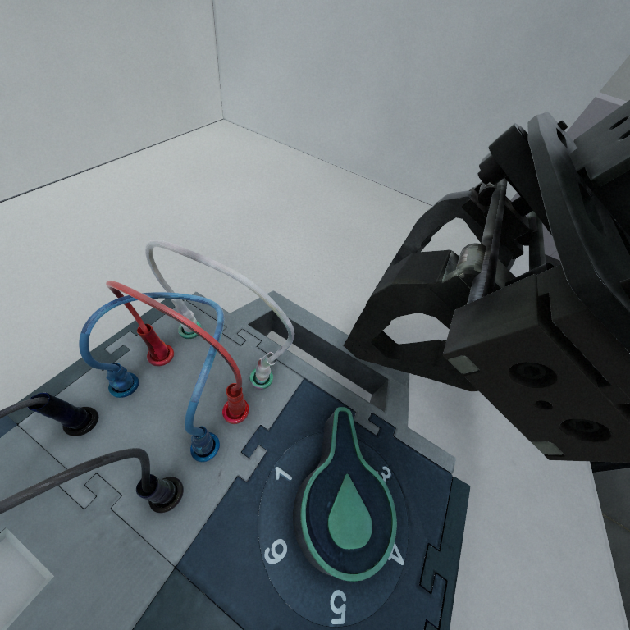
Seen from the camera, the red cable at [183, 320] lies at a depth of 8.5 cm.
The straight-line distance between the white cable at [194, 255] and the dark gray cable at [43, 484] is 7.0 cm.
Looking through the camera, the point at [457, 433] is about 25.6 cm away.
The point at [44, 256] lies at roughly 28.5 cm from the camera.
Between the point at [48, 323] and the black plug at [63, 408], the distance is 19.3 cm.
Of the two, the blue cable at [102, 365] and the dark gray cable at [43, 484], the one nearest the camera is the dark gray cable.
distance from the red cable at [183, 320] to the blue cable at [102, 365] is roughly 6.2 cm
